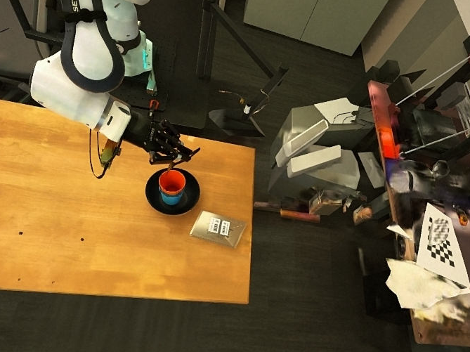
Operator: From the camera, how far is the chequered sheet at (435, 225) in centimetres? Round it. Tell me briefly.
Robot: Looks like 124 cm.
Operator: Tell me the actual length of the flat rectangular package at (207, 222). Answer in centimetres. Round it. Tell me briefly.
Robot: I'd guess 16 cm.
Operator: which is deeper the filament printer at (413, 128) or the flat rectangular package at (207, 222)
Tell me briefly.
Robot: The filament printer.
Operator: How far apart are the chequered sheet at (435, 225) and the filament printer at (413, 128) in real space, point to point in centimetres? Round it. Tell me briefly.
Robot: Around 49 cm.
